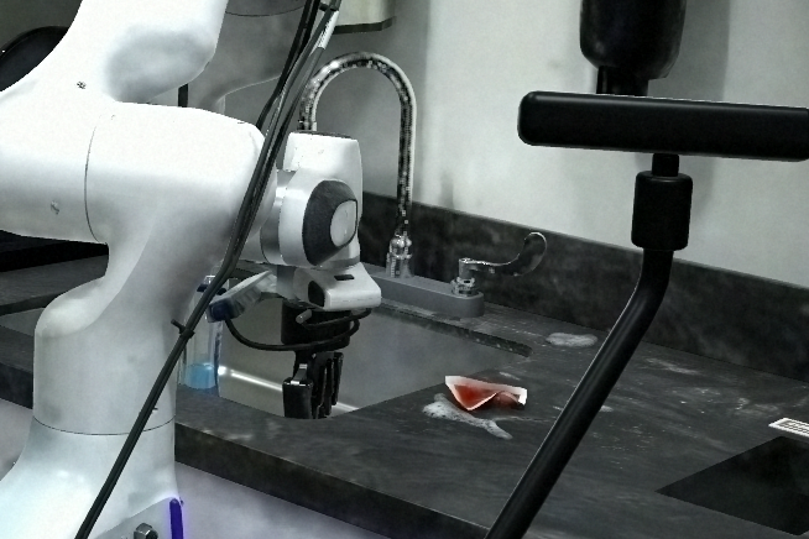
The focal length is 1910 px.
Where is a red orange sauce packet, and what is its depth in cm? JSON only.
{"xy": [466, 398], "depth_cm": 190.4}
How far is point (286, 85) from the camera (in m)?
1.446
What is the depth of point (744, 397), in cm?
199.7
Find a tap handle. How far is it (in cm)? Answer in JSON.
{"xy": [528, 262], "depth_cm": 222.1}
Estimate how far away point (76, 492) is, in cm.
143.8
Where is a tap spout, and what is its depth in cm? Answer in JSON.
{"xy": [371, 59], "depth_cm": 225.1}
